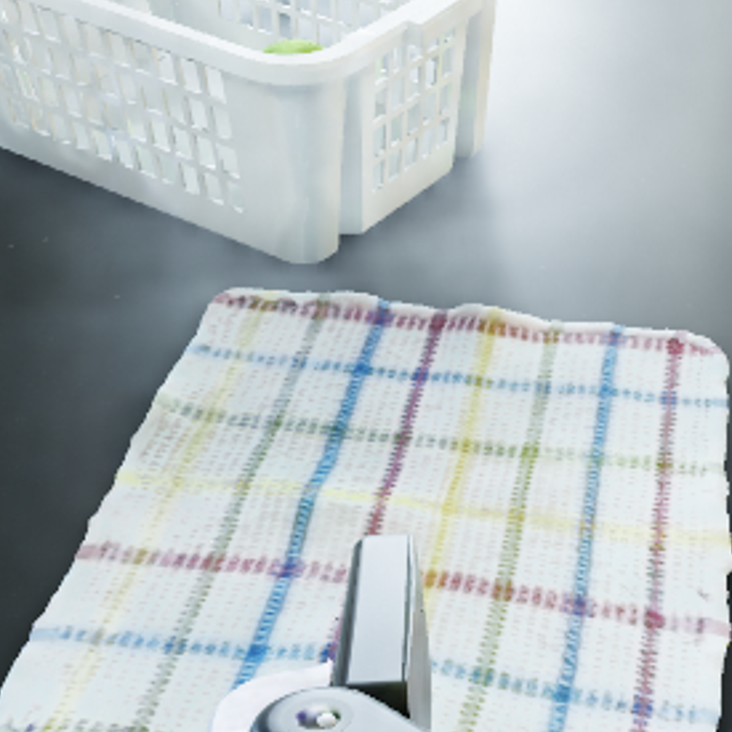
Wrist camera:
In this image, the depth of pixel (17, 589) is roughly 52 cm.
The white plastic basket at (283, 182) sits 66 cm from the camera.
The vector from pixel (264, 669) to the white plastic basket at (283, 182) has a length of 27 cm.
Comparing pixel (698, 137) and pixel (664, 600), the more distant object is pixel (698, 137).
The Euclidean distance from pixel (440, 373) to pixel (17, 589) measures 20 cm.
From the lens, pixel (264, 669) is about 47 cm away.
